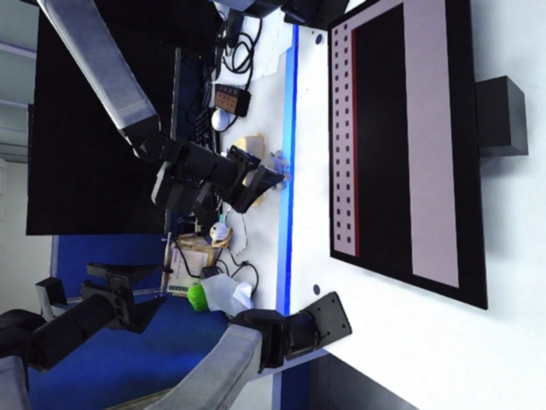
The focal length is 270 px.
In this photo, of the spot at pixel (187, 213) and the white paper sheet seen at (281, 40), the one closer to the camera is the spot at pixel (187, 213).
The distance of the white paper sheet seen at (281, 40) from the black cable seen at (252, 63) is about 13cm.
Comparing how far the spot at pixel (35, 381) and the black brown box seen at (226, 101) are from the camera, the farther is the black brown box seen at (226, 101).
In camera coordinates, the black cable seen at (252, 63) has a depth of 73cm.
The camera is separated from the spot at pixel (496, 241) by 27cm.
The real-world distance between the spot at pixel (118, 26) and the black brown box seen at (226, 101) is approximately 41cm.
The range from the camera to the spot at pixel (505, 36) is 27cm.
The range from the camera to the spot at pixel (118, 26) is 82cm.
